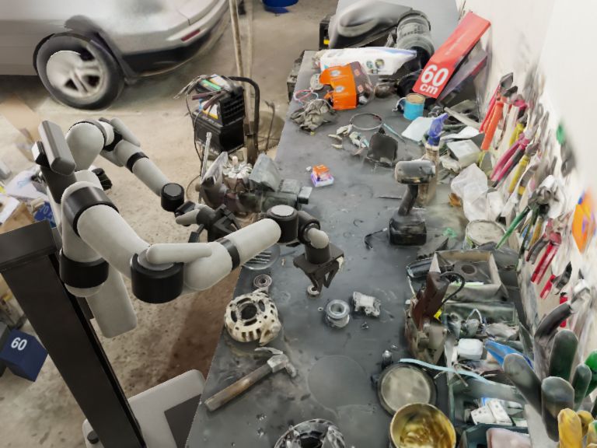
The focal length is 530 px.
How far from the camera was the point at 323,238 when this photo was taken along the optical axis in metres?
1.122

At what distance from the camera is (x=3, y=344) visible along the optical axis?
7.712 ft

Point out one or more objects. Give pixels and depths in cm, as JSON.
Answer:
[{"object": "grey pulley", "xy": [338, 314], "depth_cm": 124.6}]

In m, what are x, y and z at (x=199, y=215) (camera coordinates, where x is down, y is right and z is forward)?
(-0.024, -0.263, 1.403)

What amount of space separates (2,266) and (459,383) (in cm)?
98.9

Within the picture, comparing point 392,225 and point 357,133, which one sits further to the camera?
point 357,133

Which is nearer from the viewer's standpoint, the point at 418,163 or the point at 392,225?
the point at 418,163

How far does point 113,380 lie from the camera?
1526 millimetres

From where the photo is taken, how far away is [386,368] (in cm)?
114.3

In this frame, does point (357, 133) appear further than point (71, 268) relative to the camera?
Yes

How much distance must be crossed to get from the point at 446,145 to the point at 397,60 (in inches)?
16.73

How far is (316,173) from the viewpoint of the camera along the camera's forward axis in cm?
164.9

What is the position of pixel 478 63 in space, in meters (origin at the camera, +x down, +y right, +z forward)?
(-0.585, 0.656, 1.927)

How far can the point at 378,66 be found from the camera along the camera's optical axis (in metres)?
1.994

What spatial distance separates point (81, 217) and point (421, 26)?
5.701ft

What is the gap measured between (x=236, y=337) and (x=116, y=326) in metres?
0.342

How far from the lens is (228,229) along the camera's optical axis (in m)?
1.429

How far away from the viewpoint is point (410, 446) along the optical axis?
101.8 centimetres
